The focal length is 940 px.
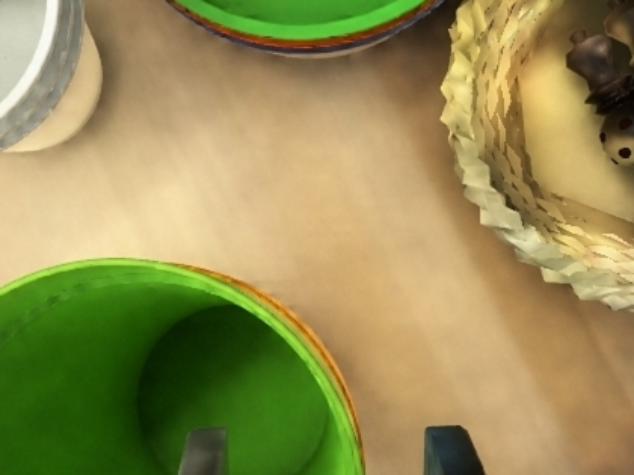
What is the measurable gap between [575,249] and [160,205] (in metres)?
0.146

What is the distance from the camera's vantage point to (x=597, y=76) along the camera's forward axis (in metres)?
0.321

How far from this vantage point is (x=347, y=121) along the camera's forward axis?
0.341m

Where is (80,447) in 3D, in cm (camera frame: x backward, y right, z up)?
(-25.7, -6.5, -5.8)

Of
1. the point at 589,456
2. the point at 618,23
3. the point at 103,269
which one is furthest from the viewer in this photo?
the point at 589,456

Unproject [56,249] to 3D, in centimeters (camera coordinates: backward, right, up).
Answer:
(-34.4, -9.6, -0.4)

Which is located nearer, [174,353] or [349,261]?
[174,353]

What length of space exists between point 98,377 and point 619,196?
188 millimetres

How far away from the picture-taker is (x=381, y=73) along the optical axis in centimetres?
34.1

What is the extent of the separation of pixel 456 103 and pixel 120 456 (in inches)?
5.87

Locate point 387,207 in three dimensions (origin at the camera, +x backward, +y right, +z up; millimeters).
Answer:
(-339, 25, 11)

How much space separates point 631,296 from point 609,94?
0.235ft

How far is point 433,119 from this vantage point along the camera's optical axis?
13.38 inches

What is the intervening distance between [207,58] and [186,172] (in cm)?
4.3

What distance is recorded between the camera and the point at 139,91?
1.132 ft

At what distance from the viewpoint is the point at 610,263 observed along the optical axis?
310mm

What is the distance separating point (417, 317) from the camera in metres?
0.337

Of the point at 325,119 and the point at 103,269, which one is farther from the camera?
the point at 325,119

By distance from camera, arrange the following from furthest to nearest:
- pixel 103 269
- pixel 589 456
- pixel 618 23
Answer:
pixel 589 456 → pixel 618 23 → pixel 103 269

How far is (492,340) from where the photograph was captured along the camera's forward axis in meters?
0.335

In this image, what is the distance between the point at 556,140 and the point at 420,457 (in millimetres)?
121

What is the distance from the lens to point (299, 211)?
0.340 meters

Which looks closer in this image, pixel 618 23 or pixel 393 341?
pixel 618 23
